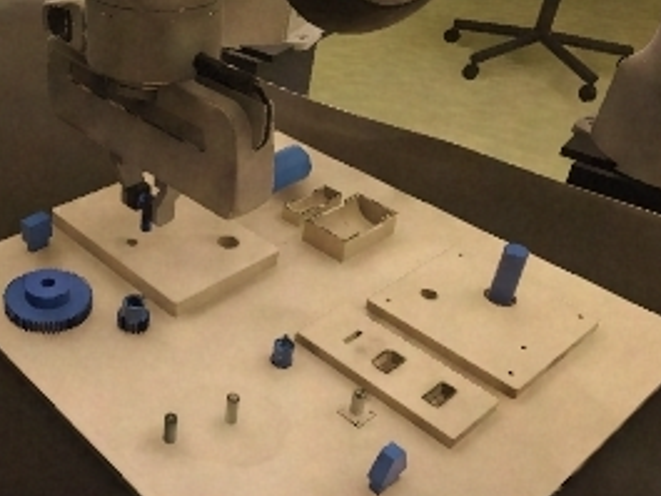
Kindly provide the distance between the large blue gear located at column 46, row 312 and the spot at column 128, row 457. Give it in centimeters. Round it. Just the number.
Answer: 13
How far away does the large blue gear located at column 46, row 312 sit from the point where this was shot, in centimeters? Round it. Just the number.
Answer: 51
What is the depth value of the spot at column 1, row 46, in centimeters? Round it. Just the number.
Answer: 92
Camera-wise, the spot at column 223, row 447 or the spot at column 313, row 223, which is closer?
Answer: spot at column 223, row 447
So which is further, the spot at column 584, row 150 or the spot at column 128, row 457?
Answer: spot at column 584, row 150
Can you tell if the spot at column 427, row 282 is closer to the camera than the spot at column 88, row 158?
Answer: yes
